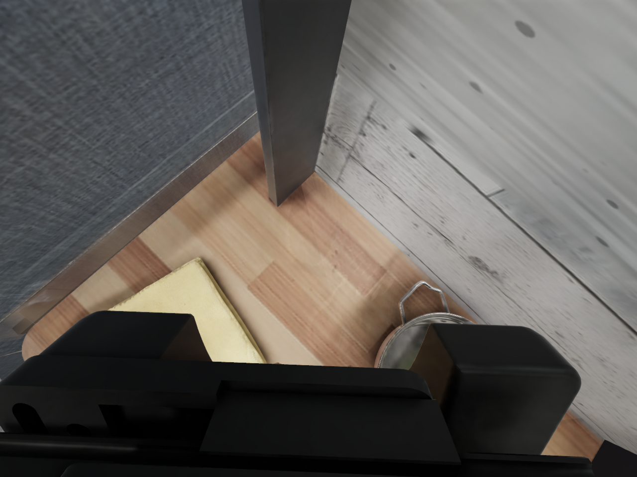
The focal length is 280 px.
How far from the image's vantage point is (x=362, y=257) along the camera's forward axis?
0.231m

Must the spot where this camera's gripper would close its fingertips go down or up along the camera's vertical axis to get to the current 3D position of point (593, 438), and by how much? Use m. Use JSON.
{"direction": "down", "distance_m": 0.087}

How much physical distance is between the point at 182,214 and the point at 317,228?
10.8 cm

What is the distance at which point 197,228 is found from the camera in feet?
0.728

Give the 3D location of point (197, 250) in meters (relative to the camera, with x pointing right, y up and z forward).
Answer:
(-0.094, -0.009, 0.219)

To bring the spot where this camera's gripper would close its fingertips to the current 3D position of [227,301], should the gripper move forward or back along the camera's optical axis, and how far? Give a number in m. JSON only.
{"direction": "forward", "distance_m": 0.059}

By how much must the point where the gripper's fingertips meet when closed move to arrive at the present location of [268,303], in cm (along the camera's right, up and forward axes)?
(-3.6, 2.1, 6.5)

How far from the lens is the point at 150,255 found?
0.705ft

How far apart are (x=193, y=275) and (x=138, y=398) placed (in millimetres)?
179

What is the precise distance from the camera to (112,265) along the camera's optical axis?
0.692 ft

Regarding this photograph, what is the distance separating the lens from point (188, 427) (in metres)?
0.042

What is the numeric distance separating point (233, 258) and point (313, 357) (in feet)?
0.322

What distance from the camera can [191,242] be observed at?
0.220 meters

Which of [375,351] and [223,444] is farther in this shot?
[375,351]

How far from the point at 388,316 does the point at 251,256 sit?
119 millimetres

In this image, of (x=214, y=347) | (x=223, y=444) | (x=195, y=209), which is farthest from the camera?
(x=195, y=209)

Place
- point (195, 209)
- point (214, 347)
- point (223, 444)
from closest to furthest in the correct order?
point (223, 444)
point (214, 347)
point (195, 209)

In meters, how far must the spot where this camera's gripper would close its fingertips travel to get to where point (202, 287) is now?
0.102

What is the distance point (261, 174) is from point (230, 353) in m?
0.140

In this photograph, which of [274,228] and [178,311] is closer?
[178,311]

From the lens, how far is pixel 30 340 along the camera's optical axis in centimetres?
19.7

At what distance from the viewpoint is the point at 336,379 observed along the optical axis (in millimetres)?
38

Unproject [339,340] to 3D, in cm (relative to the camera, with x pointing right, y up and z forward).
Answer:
(1.6, -7.9, 21.7)

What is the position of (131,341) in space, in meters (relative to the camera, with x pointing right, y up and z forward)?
(-0.030, -0.016, 0.045)

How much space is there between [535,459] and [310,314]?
188mm

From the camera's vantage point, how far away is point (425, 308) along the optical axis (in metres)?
0.228
